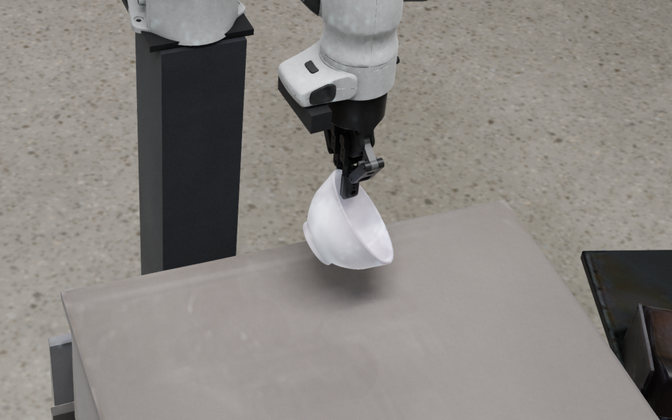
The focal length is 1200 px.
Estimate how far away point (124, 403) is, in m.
1.339
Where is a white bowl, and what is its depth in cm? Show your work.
Pixel: (361, 227)
Endpoints: (319, 187), (367, 268)
Size in pixels = √((367 − 319)² + (268 − 187)²) = 94 px
True size ≈ 11.1 cm
Depth = focal length × true size / size in pixels = 1200 × 11.1 / 94 = 141.7 cm
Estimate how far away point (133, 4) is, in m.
1.900
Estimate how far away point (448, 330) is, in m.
1.465
